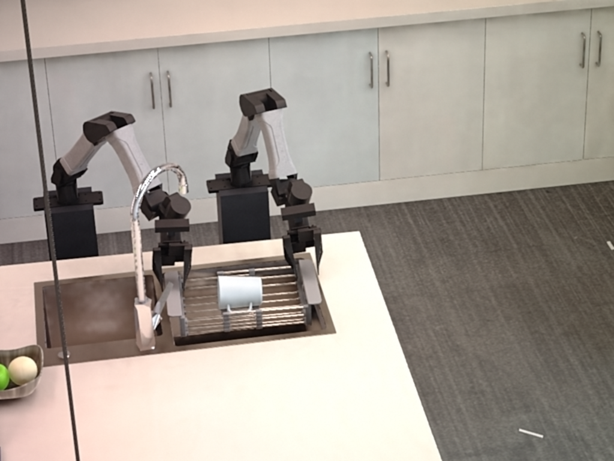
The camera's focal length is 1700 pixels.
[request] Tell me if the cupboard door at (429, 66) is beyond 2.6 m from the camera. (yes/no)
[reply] Yes
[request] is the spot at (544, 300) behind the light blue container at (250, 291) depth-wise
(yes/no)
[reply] Yes
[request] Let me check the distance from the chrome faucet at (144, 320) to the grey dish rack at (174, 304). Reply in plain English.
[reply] Taking depth into account, the chrome faucet at (144, 320) and the grey dish rack at (174, 304) are 0.23 m apart.
